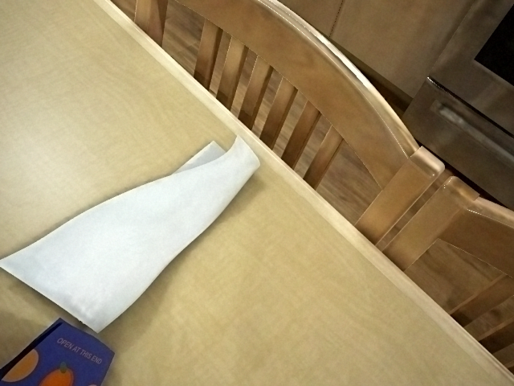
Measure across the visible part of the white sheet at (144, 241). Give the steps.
Real size ≈ 22.7 cm
Edge pixels: (47, 297), (244, 184)
Size in the image = √((244 - 47)² + (297 - 184)²) = 227 px
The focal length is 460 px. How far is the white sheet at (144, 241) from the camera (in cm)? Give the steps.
Distance = focal length × real size / size in the image = 460 × 22.7 / 227 = 46.0 cm
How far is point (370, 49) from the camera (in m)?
1.669
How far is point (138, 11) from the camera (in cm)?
65.4
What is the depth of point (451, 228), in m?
0.462
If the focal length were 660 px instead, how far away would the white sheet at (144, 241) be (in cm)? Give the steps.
Distance = focal length × real size / size in the image = 660 × 22.7 / 227 = 66.0 cm
